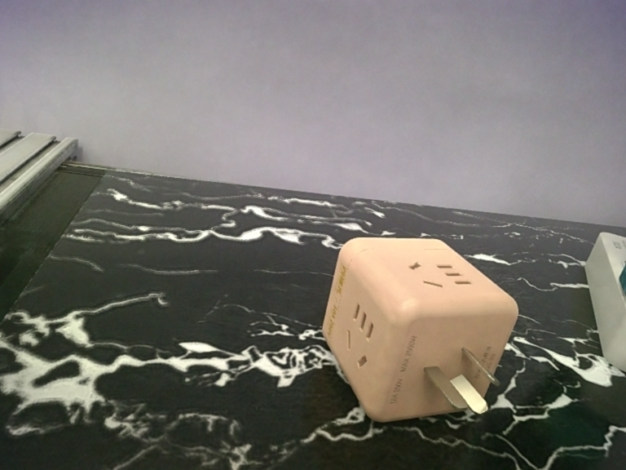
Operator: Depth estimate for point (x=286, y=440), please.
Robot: 17.2 cm.
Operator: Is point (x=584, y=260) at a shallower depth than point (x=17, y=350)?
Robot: No.
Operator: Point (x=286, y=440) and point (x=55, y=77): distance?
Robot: 40.6 cm.
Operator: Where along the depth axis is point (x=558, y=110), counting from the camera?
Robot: 53.1 cm.
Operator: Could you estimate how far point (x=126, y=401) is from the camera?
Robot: 17.5 cm.
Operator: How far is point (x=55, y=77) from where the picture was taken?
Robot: 43.0 cm.
